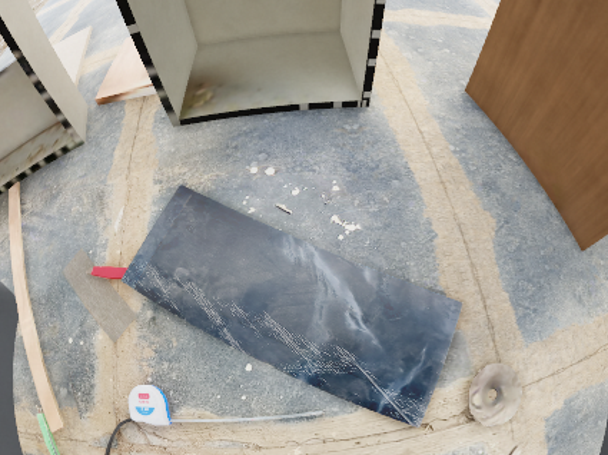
- How wide does the dark rectangular panel at pixel x=226, y=288 measure?
A. 19.8 centimetres B. 9.4 centimetres C. 4.4 centimetres
- A. 19.8 centimetres
- The disc vs the grey brown laminate strip at pixel x=108, y=318, which is nearer the lens?
A. the grey brown laminate strip B. the disc
- B. the disc
